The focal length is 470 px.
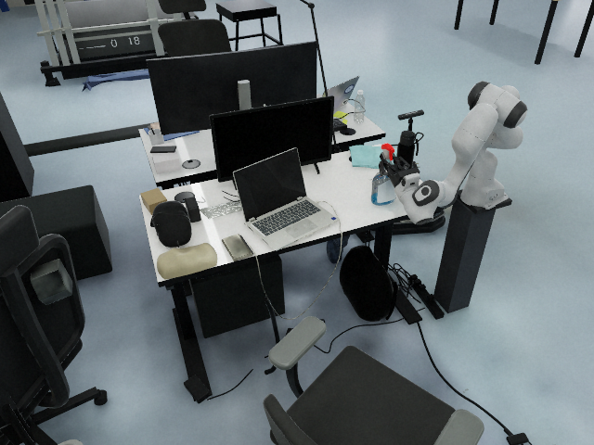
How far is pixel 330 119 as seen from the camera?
2.153 m

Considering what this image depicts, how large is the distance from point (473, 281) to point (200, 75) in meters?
1.726

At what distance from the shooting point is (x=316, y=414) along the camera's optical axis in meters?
1.584

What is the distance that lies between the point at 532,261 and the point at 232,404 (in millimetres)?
1978

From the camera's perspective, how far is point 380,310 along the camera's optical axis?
8.002ft

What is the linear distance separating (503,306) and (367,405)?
4.423 ft

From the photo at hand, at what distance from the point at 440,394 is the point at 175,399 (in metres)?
1.232

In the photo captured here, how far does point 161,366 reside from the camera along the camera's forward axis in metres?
2.354

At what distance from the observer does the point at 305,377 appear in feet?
7.444

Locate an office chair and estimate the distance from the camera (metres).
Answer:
(360, 388), 1.655 metres

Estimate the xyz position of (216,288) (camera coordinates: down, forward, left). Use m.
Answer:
(0.322, 2.302, 0.388)

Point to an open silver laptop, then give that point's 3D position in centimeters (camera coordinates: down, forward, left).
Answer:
(259, 192), at (-12.6, 196.2, 15.5)

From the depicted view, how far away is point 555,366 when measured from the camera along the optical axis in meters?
2.258

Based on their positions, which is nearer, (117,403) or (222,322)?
(117,403)

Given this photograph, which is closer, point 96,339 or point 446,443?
point 446,443

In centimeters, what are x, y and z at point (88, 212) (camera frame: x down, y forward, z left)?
(-5.7, 275.9, 119.4)

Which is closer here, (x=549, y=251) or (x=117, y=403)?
(x=117, y=403)

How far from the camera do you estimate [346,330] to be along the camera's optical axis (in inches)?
97.61

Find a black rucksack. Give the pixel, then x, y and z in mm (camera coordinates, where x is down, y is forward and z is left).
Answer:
[366, 273], at (270, 2453, -365)

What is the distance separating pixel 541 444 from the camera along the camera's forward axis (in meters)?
1.959
